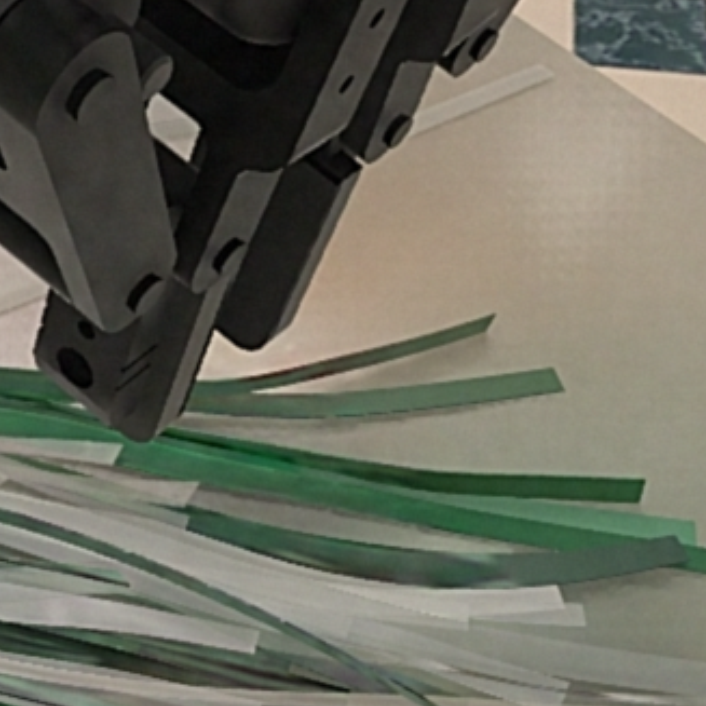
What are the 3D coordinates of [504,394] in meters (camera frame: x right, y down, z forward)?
(0.044, 0.012, 0.520)

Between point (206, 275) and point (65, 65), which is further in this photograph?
point (206, 275)

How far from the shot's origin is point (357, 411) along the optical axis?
507 millimetres

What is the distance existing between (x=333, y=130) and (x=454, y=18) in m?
0.024

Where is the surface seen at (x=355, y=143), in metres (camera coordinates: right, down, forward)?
(0.000, -0.028, 0.234)

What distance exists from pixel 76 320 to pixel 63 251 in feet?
0.167

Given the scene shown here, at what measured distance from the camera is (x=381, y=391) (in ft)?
1.687

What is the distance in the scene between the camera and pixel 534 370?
529 millimetres

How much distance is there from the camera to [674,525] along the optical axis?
0.487 m

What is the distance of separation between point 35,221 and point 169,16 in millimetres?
35

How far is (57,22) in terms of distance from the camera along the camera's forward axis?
0.146 meters

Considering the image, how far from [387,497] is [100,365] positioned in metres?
0.263

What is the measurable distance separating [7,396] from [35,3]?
35.5 centimetres

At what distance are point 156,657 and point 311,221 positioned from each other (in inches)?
8.76

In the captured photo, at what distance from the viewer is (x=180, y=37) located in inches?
7.66

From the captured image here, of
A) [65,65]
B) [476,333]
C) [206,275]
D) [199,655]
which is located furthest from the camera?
[476,333]

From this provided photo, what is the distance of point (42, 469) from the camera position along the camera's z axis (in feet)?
1.583

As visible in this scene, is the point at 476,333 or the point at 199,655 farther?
the point at 476,333

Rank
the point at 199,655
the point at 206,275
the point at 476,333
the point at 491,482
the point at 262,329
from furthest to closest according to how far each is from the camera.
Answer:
the point at 476,333 > the point at 491,482 > the point at 199,655 > the point at 262,329 > the point at 206,275

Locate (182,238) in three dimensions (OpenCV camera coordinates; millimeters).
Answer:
(-20, -13, 206)

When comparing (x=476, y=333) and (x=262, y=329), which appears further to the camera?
(x=476, y=333)

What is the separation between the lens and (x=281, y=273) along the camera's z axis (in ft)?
0.822

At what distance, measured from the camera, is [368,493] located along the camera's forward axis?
486 mm
